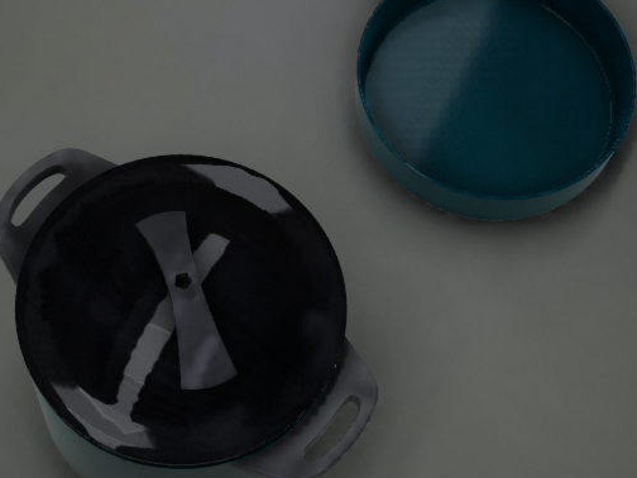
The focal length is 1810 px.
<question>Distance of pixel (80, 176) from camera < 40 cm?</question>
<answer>no</answer>
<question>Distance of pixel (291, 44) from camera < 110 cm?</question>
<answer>yes</answer>
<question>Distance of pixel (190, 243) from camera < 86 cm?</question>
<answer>yes</answer>
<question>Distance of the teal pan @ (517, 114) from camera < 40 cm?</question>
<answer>no</answer>
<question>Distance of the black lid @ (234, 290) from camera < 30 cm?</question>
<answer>no</answer>
